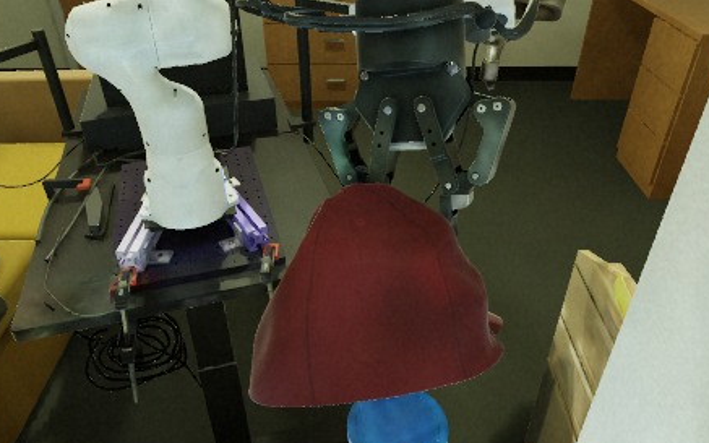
Seen from the camera, of the maroon cap located at x=411, y=330 and the point at x=545, y=10 the further one is the point at x=545, y=10.
Seen from the camera, of the point at x=57, y=159 and the point at x=360, y=10 the further one is the point at x=57, y=159.
Seen from the camera, of the point at x=39, y=172 and the point at x=211, y=86 the further one is the point at x=39, y=172.
As the crow flies, the point at x=116, y=129 to the maroon cap located at x=411, y=330 is 124 centimeters.
The z-distance from the camera to the point at x=116, y=129 is 134 centimeters.
The estimated depth of the point at x=231, y=176 from the camera is 123 centimeters.
A straight line from the point at x=545, y=10 to the point at x=57, y=159 would be 183 centimeters long.
